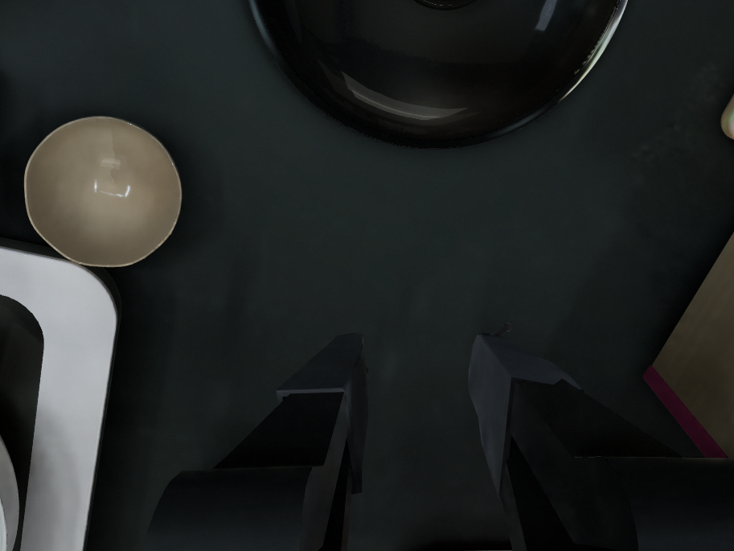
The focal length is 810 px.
### Estimate how far from the lens the beige half egg shell at x=127, y=171 is.
a: 18.7 centimeters
b: 26.6 centimeters
b

### How far is the beige half egg shell at x=127, y=171 located from point x=534, y=2?
a: 26.5 centimeters
b: 13.9 centimeters
c: 50.4 centimeters
d: 95.9 centimeters
b

### how far away is point x=534, y=2 from the camera in this shot
a: 24.4 centimeters
b: 11.2 centimeters
a

### Any idea how far point x=121, y=474 is from point x=471, y=325?
a: 3.1 centimeters
b: 6.7 centimeters
c: 14.4 centimeters
c

### the depth at point x=121, y=474?
a: 14.1 centimeters
b: 6.5 centimeters
c: 30.7 centimeters
c

### Which is at a greater distance from the camera, point x=471, y=325 or point x=46, y=359?
a: point x=46, y=359
b: point x=471, y=325
b

### From point x=46, y=359, how far is point x=70, y=96?
a: 1.9 centimeters
b: 4.0 centimeters
c: 17.6 centimeters
d: 8.4 centimeters
d

### How far back from the lens is point x=342, y=53?
a: 111.8 centimeters
b: 238.4 centimeters
c: 52.5 centimeters
d: 24.6 centimeters
d

